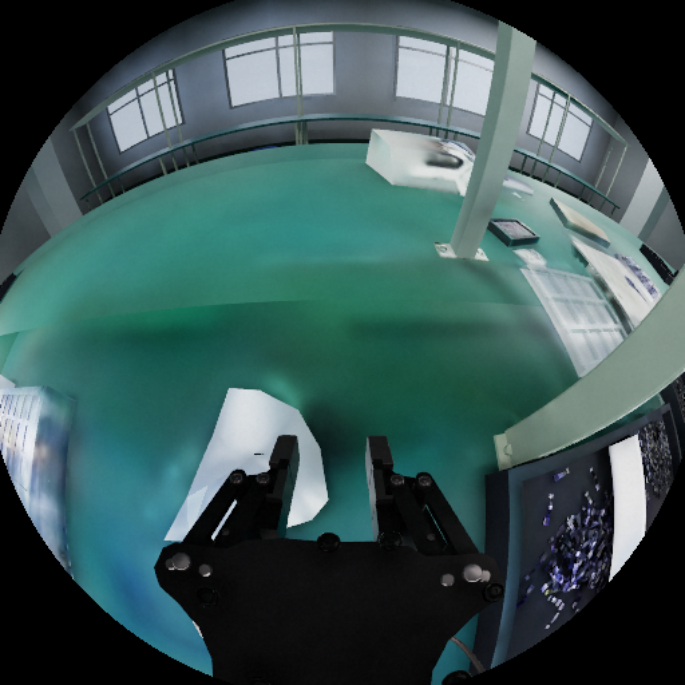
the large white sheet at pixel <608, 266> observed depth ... 14.5 in
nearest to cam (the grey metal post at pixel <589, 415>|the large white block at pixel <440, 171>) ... the grey metal post
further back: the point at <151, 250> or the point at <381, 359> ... the point at <151, 250>
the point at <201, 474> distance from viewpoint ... 6.8 in
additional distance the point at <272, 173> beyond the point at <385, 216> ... 7.1 in
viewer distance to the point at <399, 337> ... 10.3 in
